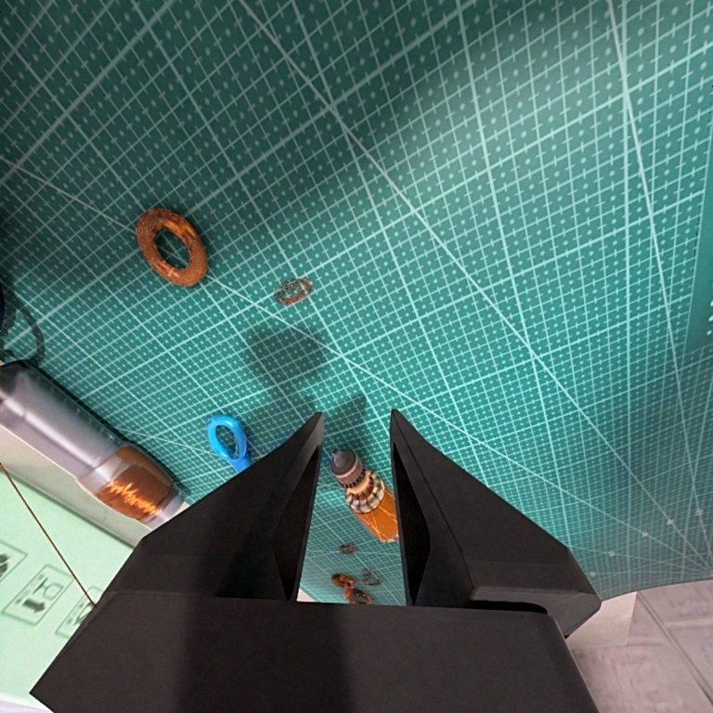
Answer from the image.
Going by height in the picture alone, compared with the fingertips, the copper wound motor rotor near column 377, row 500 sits lower.
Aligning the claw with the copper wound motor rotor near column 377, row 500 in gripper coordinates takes 1 cm right and 9 cm down.
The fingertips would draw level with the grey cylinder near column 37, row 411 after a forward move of 3 cm.
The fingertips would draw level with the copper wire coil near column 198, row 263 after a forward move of 5 cm.
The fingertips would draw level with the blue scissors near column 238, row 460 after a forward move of 4 cm.
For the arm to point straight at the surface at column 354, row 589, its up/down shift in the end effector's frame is 31 cm down.
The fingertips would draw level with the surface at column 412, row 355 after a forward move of 5 cm.
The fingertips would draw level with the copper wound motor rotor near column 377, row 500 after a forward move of 2 cm.
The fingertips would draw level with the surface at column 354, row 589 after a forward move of 5 cm.
